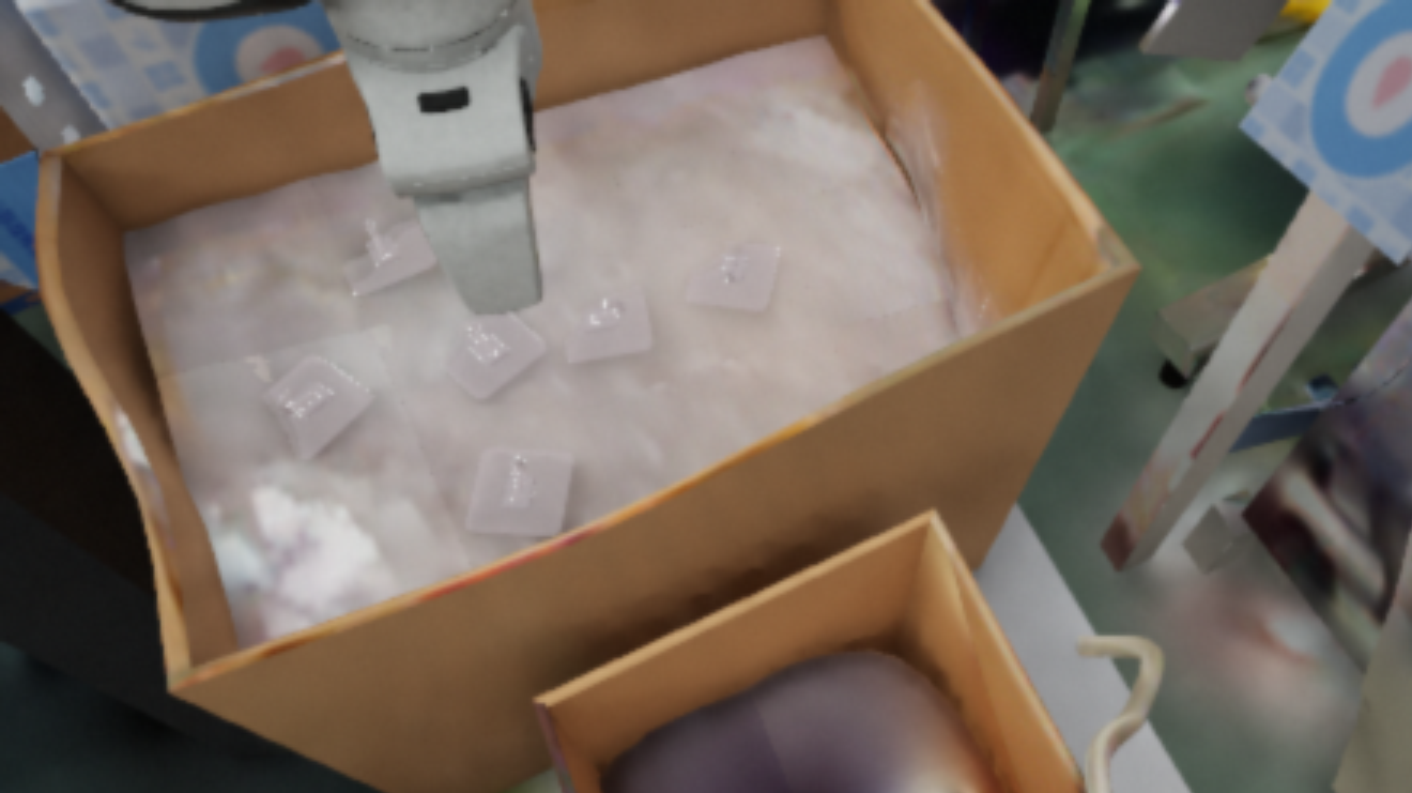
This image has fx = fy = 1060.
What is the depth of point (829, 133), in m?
0.82
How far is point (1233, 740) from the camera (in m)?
1.37
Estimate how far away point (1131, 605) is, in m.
1.46
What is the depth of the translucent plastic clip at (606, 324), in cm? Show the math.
Actual size ≈ 5.2 cm
Opposite edges: (571, 331), (647, 317)
Size in pixels = √((647 - 571)² + (331 - 317)²) = 77 px
Depth = focal length × actual size / size in pixels = 1060 × 5.2 / 77 = 71.6 cm
